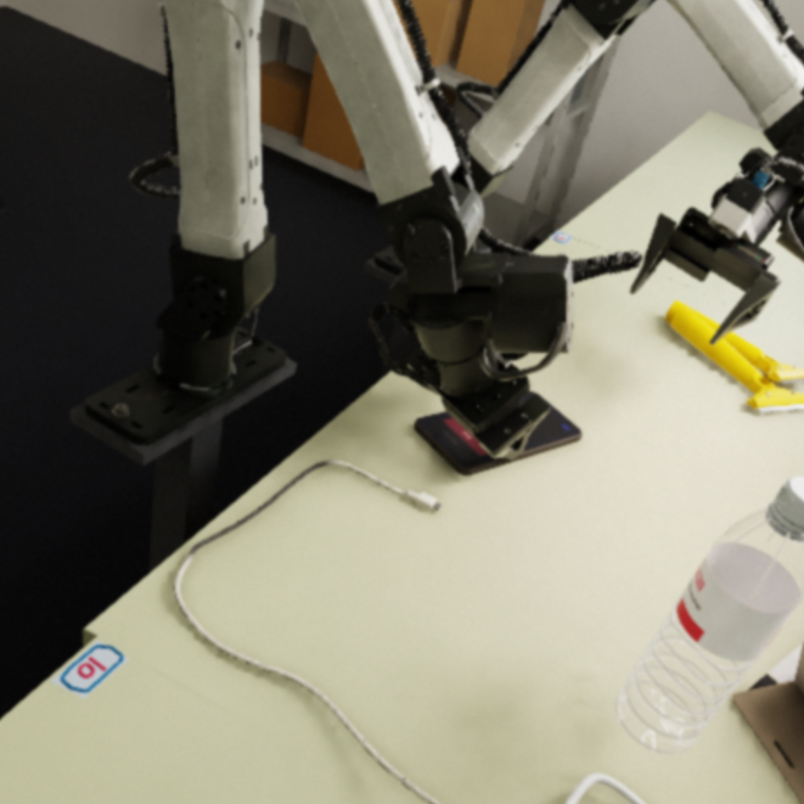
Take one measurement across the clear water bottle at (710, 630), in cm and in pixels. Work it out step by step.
Real span ~ 6.3 cm
Edges: (673, 605), (756, 661)
Span in pixels = sqrt((756 - 673)**2 + (661 - 605)**2) = 100 px
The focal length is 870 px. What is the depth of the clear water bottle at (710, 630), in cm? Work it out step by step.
Depth = focal length * real span / span in pixels = 870 * 6.3 / 100 = 54.8 cm
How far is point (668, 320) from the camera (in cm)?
118.0
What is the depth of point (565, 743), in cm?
61.0
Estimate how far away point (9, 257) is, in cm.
225.0
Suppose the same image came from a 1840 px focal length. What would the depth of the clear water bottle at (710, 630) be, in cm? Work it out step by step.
Depth = focal length * real span / span in pixels = 1840 * 6.3 / 100 = 115.9 cm
